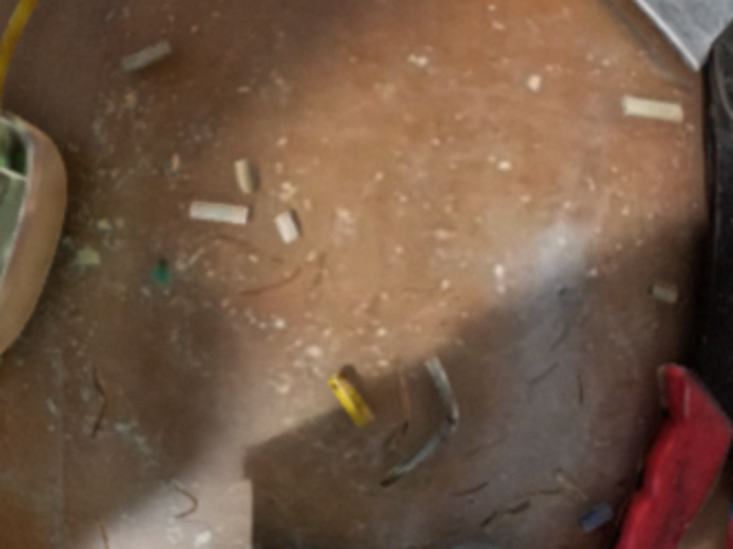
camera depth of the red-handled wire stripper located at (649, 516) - 11.0 cm
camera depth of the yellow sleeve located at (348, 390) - 11.2 cm
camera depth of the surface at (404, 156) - 11.5 cm
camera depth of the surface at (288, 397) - 11.6 cm
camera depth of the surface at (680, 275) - 12.0 cm
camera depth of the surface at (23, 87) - 10.8 cm
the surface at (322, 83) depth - 11.3 cm
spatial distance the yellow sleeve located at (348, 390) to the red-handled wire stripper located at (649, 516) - 8.7 cm
